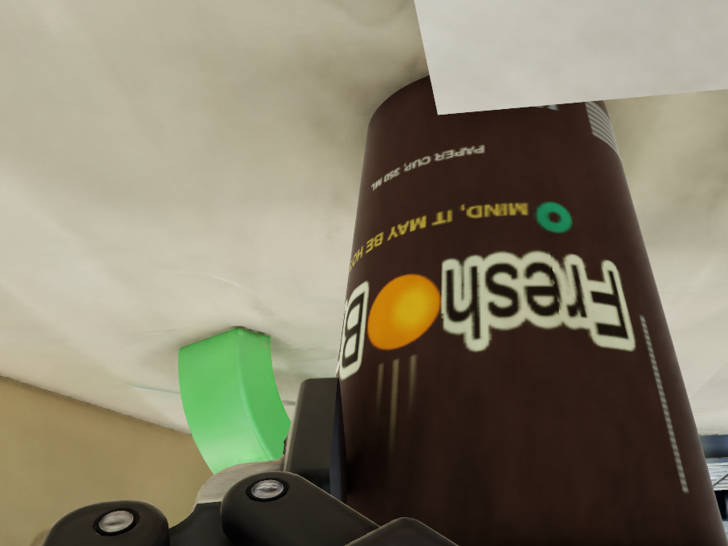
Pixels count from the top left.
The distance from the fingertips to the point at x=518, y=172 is 4.4 centimeters.
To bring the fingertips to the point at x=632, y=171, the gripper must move 3.2 centimeters to the right, 3.0 centimeters up and 7.6 centimeters forward.
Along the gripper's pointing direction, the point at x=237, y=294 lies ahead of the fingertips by 14.2 centimeters.
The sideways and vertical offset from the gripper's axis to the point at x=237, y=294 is 9.2 centimeters to the left and 2.7 centimeters down.
